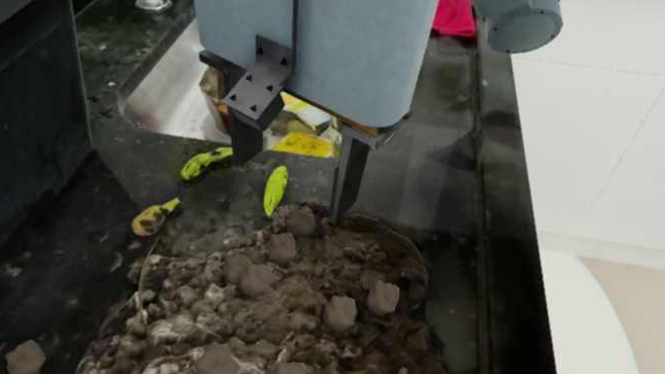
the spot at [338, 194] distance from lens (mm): 342
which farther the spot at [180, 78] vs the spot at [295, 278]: spot at [180, 78]
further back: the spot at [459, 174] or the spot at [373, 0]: spot at [459, 174]
